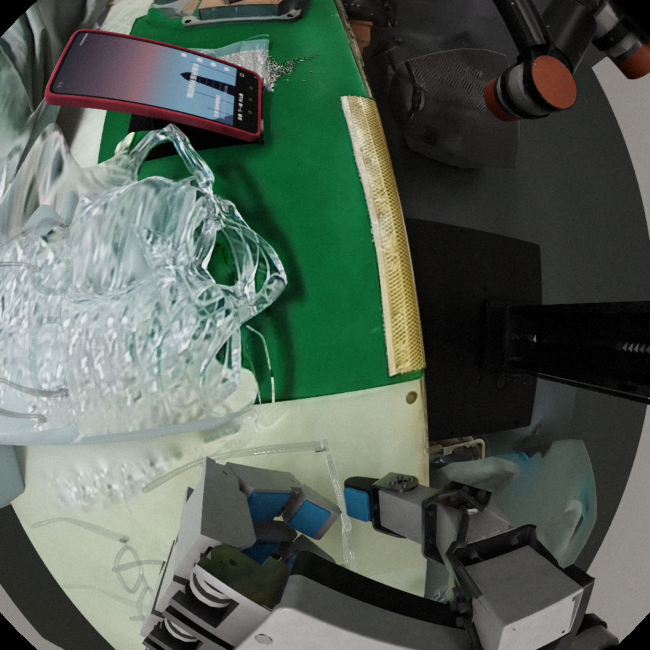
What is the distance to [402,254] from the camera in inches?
9.18

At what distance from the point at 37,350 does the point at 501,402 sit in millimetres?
876

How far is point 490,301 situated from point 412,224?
0.858 feet

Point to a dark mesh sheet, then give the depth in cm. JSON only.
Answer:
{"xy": [429, 115], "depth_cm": 68.1}

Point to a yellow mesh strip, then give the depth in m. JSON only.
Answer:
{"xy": [384, 223], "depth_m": 0.230}

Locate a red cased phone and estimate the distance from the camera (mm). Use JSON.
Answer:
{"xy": [177, 89], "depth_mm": 147}

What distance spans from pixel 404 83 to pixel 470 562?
973 millimetres

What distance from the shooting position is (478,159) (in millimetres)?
701

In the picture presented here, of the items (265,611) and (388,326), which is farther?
(388,326)

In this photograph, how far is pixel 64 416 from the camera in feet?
0.57

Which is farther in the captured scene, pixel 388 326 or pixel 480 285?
pixel 480 285

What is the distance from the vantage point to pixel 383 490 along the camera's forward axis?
152 mm

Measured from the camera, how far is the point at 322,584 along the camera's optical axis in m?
0.07

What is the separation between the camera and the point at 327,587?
0.07 m

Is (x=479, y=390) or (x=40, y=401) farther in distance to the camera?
(x=479, y=390)

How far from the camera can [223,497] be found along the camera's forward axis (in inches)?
4.18

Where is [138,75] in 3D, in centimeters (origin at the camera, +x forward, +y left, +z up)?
(12.4, 12.8, 17.1)

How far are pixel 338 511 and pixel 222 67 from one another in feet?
1.12

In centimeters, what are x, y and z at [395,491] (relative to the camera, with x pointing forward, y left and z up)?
(14.4, -3.9, -9.2)

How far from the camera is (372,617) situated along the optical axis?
61mm
